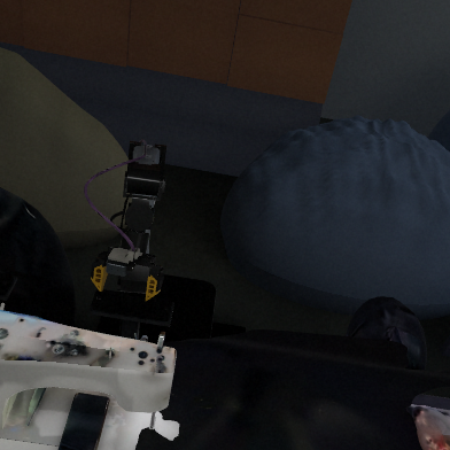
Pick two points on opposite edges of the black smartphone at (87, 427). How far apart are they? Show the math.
Physical span ≈ 7.9 cm
Endpoints: (66, 422), (102, 431)
Apparent span = √((102 − 66)² + (431 − 422)²) = 37 px
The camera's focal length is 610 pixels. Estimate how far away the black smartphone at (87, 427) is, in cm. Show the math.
Distance from the camera = focal length × physical span / apparent span = 610 × 7.9 / 37 = 130.2 cm
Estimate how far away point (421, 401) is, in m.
1.540
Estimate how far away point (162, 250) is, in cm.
296.8
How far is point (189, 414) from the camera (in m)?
1.377
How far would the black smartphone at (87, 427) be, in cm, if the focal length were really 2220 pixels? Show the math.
Distance from the camera = focal length × physical span / apparent span = 2220 × 7.9 / 37 = 474.0 cm
